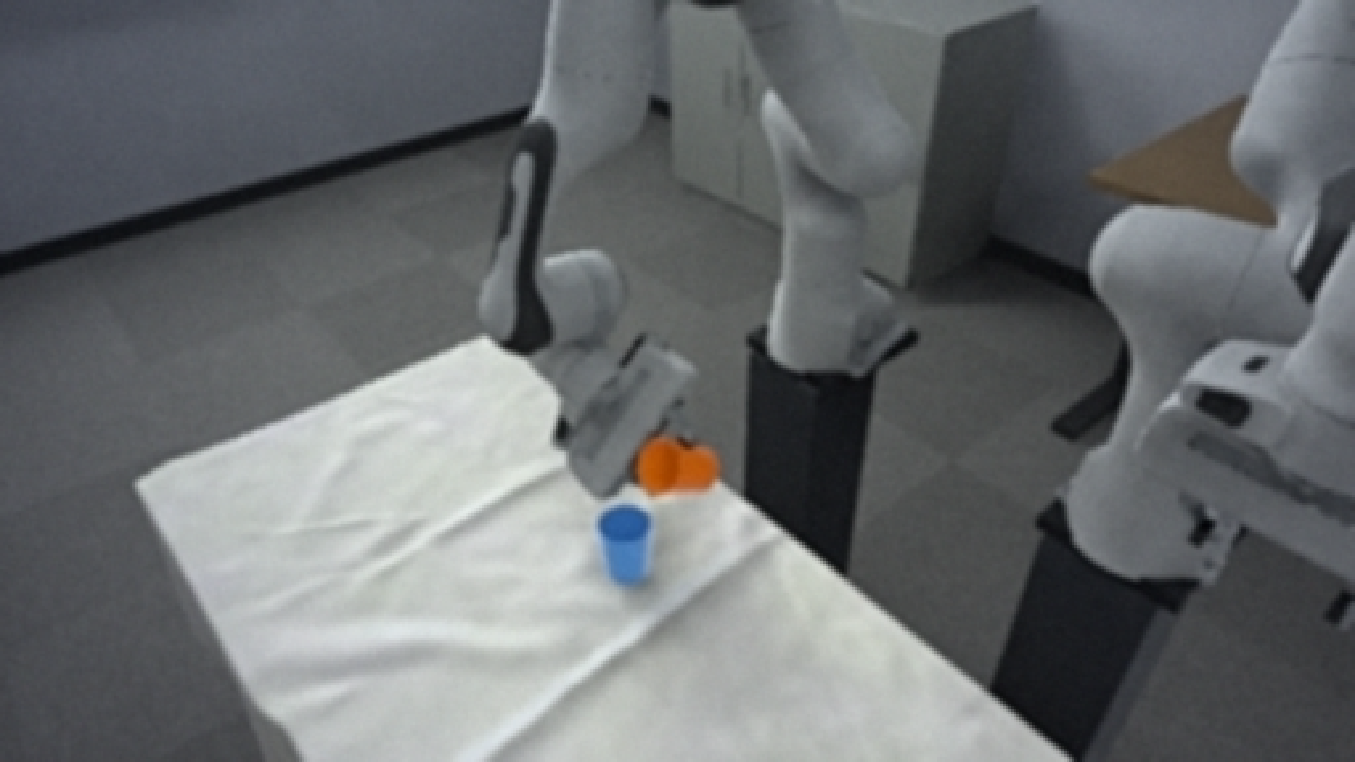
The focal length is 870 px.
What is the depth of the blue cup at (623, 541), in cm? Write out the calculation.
Actual size ~ 9.1 cm
Edges: (623, 506), (623, 584)
Size in pixels = 584 - 506 = 78 px
Distance = focal length * actual size / size in pixels = 870 * 9.1 / 78 = 101.5 cm
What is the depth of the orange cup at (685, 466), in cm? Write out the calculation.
Actual size ~ 9.1 cm
Edges: (638, 466), (717, 466)
Size in pixels = 717 - 638 = 79 px
Distance = focal length * actual size / size in pixels = 870 * 9.1 / 79 = 100.2 cm
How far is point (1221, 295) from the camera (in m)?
0.771
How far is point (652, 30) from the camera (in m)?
0.885
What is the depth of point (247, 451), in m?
1.244
